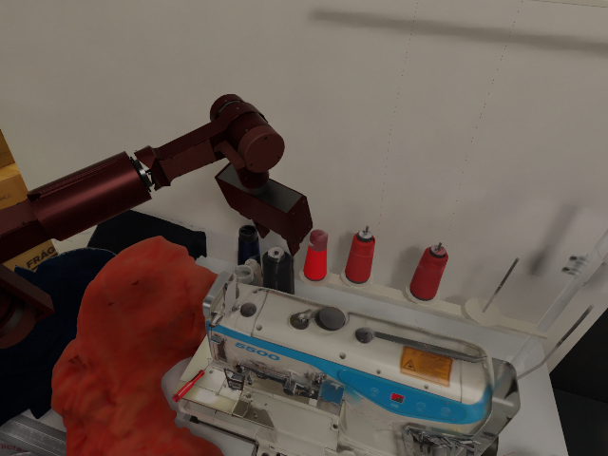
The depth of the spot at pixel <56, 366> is 718 mm.
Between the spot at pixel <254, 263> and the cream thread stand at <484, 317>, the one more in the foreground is the cream thread stand at <484, 317>.
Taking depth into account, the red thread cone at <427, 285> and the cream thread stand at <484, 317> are 140 mm apart.
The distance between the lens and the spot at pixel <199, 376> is 666 mm.
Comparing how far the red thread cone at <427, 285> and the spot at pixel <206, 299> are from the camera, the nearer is the spot at pixel <206, 299>.
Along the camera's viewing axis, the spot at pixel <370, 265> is 784 mm out.
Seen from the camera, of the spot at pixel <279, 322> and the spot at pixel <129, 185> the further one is the spot at pixel <279, 322>.
